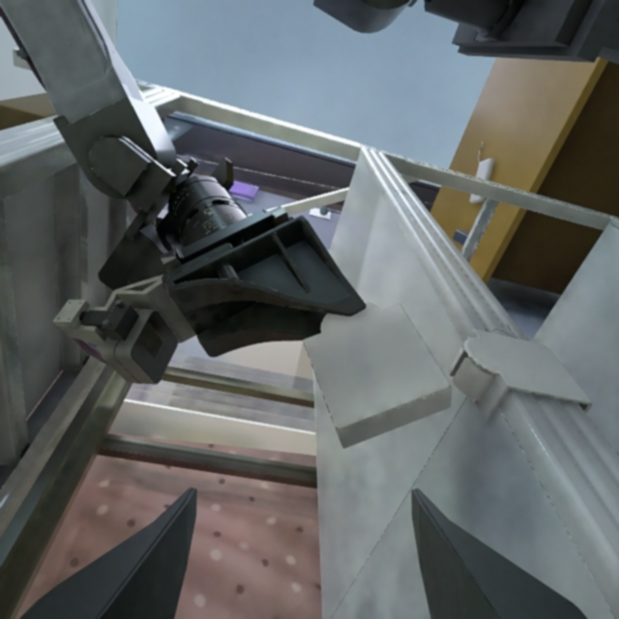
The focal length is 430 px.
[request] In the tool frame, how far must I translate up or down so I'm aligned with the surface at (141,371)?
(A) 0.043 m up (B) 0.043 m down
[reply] (A) 0.043 m up
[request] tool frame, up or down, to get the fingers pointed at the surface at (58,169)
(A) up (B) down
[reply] (A) up
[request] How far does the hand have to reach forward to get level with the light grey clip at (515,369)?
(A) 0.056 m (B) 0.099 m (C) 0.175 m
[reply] (B) 0.099 m
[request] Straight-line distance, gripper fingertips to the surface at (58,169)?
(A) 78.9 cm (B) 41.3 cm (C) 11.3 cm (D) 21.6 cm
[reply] (B) 41.3 cm
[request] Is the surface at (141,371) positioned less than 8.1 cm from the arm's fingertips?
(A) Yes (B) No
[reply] (B) No
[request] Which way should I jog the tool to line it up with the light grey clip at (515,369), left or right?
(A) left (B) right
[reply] (B) right
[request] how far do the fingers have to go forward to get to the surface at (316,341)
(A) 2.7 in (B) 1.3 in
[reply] (A) 2.7 in
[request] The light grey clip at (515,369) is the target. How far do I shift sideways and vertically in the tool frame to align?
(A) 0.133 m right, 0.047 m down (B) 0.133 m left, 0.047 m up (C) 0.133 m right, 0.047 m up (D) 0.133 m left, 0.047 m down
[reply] (C) 0.133 m right, 0.047 m up
